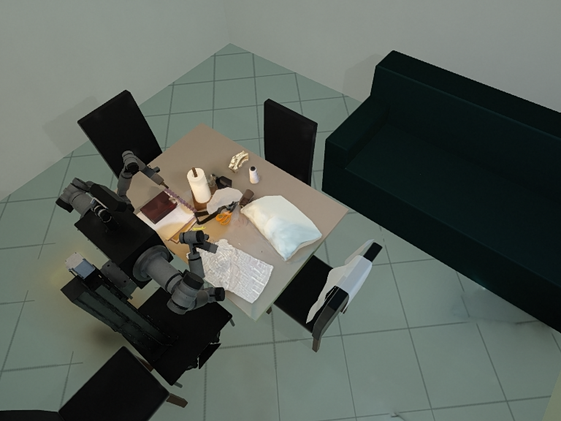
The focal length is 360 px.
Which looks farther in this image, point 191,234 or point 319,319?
point 319,319

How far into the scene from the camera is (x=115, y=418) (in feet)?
5.865

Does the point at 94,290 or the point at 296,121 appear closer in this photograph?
the point at 94,290

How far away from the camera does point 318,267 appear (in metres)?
2.186

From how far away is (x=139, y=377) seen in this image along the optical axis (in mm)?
1888

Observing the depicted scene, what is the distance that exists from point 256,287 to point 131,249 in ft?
2.222

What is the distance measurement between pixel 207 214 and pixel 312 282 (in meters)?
0.731

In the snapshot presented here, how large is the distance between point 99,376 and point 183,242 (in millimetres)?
971

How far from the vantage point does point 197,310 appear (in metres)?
2.217

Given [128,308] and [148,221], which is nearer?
[128,308]

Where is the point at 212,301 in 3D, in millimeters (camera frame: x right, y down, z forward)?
(-306, 408, 1612)

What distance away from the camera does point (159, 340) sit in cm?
198.8

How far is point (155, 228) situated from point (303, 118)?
3.498ft

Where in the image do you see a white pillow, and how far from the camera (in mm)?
(283, 225), 1877 mm

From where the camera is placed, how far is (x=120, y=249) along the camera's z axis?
1.325 meters

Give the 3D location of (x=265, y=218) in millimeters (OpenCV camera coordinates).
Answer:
(-79, 45, 1908)

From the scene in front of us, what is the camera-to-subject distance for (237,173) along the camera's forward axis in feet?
7.243

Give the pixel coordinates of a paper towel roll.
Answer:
(196,185)

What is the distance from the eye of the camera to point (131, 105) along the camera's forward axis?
7.972 feet
